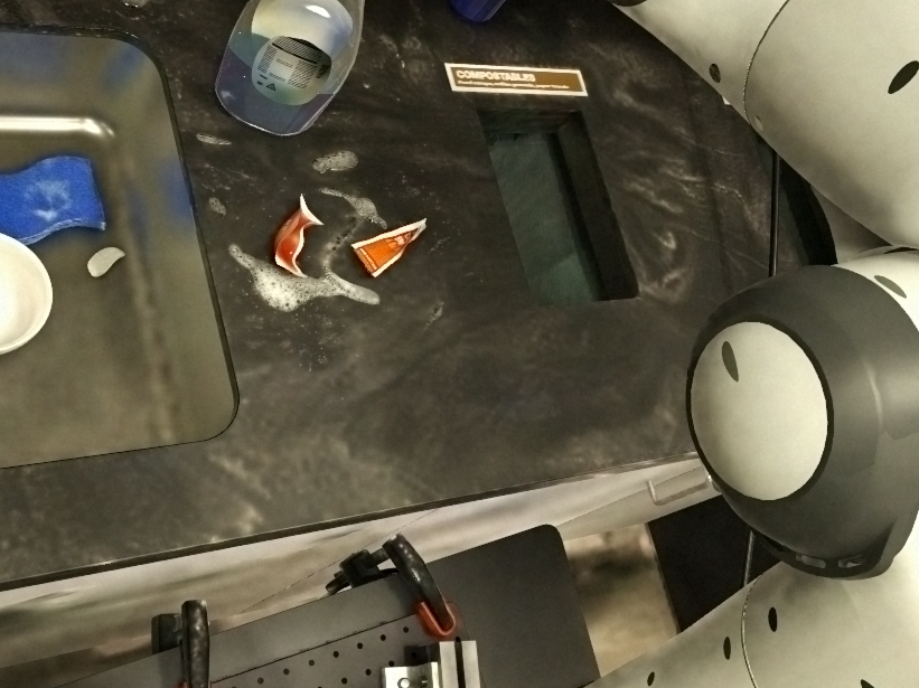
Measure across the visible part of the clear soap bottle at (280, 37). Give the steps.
Physical size: about 10.3 cm
Endpoints: (236, 23), (354, 62)
Apparent size = sqrt((354 - 236)^2 + (62 - 23)^2) = 124 px
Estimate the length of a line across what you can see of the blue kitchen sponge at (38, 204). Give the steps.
Physical size: about 7.0 cm
Endpoints: (31, 165), (44, 235)
Apparent size = sqrt((44 - 31)^2 + (235 - 165)^2) = 71 px
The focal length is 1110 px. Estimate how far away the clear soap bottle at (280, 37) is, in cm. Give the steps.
Depth = focal length * physical size / apparent size = 1110 * 10.3 / 124 = 92.2 cm
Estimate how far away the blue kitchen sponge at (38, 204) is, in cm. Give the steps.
Depth = focal length * physical size / apparent size = 1110 * 7.0 / 71 = 109.4 cm
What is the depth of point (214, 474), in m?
0.915
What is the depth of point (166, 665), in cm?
96.1
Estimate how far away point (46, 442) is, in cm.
100.5
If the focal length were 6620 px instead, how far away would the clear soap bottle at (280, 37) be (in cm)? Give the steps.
Depth = focal length * physical size / apparent size = 6620 * 10.3 / 124 = 549.9 cm
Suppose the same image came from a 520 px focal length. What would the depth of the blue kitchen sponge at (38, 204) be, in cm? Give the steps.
Depth = focal length * physical size / apparent size = 520 * 7.0 / 71 = 51.3 cm
